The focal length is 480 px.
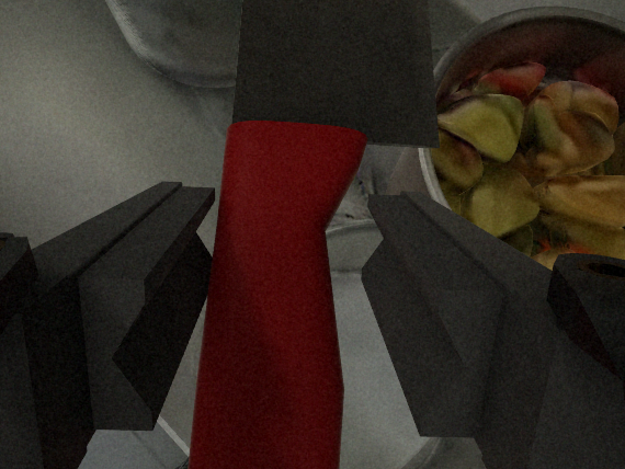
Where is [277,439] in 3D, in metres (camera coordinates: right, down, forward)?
(-0.006, 0.038, 0.088)

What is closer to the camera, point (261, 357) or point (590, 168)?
point (261, 357)

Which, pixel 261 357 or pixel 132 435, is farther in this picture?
pixel 132 435

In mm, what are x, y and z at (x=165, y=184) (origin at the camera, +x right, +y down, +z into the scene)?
(-32, -11, 104)

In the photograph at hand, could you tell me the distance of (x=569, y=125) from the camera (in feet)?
0.648

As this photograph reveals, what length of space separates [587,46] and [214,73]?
178 mm

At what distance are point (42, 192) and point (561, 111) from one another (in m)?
0.254

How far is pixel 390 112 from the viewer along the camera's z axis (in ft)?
0.407

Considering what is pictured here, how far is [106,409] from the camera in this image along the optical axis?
5.9 centimetres

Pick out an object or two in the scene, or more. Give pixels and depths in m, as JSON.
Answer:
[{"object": "pepper chunk", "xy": [568, 153], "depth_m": 0.194}]

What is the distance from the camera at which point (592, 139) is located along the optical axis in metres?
0.197

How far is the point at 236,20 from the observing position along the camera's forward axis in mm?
222

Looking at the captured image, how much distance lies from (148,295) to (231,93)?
0.780 ft

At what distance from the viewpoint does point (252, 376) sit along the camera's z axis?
0.300ft

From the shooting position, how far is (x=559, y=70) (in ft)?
0.730

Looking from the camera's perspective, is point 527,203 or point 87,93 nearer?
point 527,203

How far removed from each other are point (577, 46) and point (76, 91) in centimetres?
25.4

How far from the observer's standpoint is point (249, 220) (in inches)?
4.02
